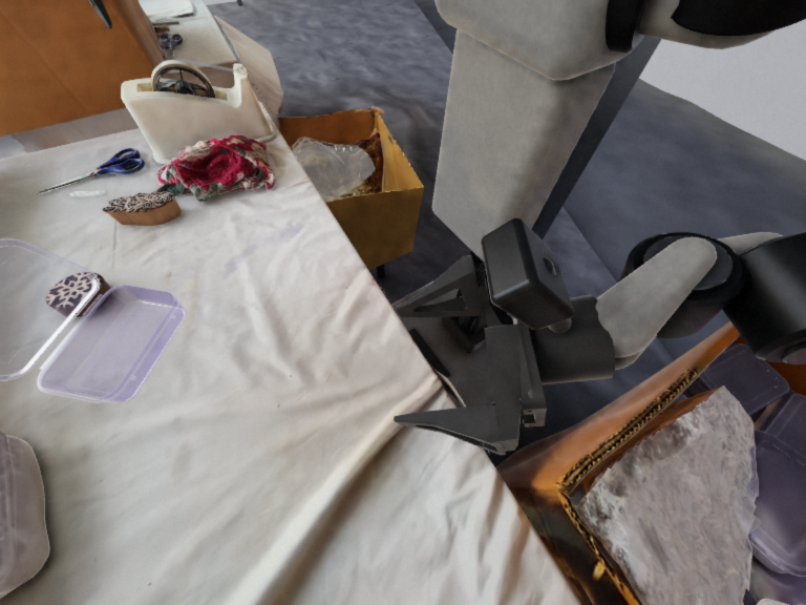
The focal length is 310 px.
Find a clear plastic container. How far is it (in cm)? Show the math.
Location: (79, 371)
Edge pixels: (80, 319), (148, 375)
Size in pixels = sqrt((148 - 80)^2 + (375 - 319)^2) = 88 px
Real size: about 10.4 cm
Depth = focal length * real size / size in pixels = 310 * 10.4 / 88 = 36.6 cm
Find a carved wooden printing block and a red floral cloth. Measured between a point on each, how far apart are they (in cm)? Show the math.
Carved wooden printing block: at (134, 211), depth: about 45.7 cm
Red floral cloth: at (205, 179), depth: about 51.6 cm
Difference in the image plane: about 9.8 cm
Depth difference = 51.6 - 45.7 = 5.9 cm
Distance = sqrt(difference in the image plane^2 + depth difference^2) = sqrt(9.8^2 + 5.9^2) = 11.4 cm
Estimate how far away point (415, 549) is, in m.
0.284
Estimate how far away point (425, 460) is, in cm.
32.5
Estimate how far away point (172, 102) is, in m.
0.508
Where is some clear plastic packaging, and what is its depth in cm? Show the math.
Location: (327, 159)
Edge pixels: (325, 145), (353, 188)
Size in pixels = sqrt((353 - 325)^2 + (188 - 145)^2) = 51 px
Real size: about 15.6 cm
Depth = focal length * real size / size in pixels = 310 * 15.6 / 51 = 94.8 cm
